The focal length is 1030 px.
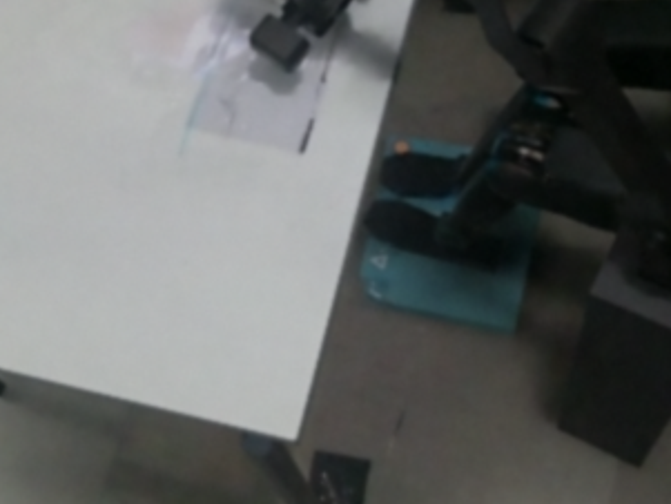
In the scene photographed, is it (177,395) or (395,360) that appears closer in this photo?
(177,395)

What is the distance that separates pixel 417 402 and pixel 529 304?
10.35 inches

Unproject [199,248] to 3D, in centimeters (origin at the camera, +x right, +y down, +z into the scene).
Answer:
(-15.0, -0.4, 113.3)

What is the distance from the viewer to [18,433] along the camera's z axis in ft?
6.115

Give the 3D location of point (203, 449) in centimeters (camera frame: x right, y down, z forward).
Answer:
(-23.0, 34.1, 181.0)

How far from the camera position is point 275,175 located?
1.157 m

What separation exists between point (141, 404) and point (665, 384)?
0.652 m

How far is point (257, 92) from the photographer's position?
120.3cm

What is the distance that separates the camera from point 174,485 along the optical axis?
179.2 cm

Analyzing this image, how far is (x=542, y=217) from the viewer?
74.74 inches

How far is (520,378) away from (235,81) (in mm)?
832

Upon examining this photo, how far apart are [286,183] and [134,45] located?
0.284 metres

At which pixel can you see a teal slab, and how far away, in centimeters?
(478, 293), 181.7 centimeters

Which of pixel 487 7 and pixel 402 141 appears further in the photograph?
pixel 402 141

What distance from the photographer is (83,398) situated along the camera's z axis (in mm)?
1875

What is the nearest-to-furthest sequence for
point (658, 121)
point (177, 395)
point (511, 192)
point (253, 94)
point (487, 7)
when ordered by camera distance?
point (487, 7)
point (177, 395)
point (253, 94)
point (511, 192)
point (658, 121)

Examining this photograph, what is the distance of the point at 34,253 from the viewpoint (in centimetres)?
115.7

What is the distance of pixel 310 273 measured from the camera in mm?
1104
